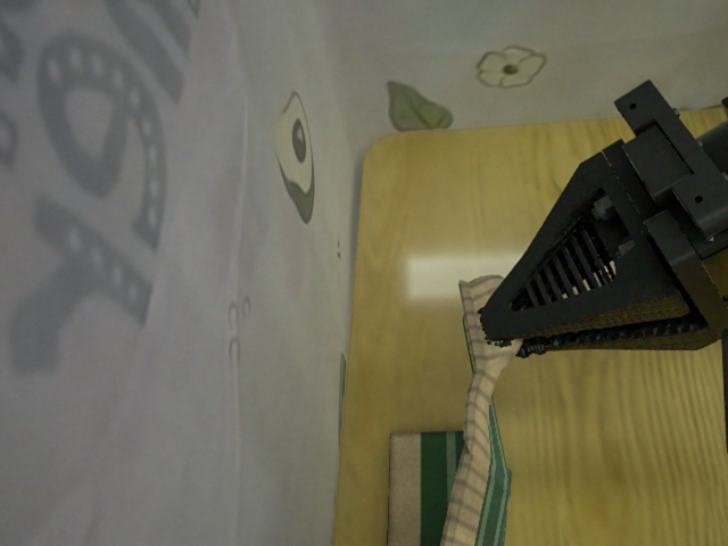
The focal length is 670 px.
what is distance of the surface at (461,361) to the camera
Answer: About 543 millimetres
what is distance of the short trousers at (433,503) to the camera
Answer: About 481 millimetres
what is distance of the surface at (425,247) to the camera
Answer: About 603 millimetres
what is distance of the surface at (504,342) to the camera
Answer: About 269 millimetres
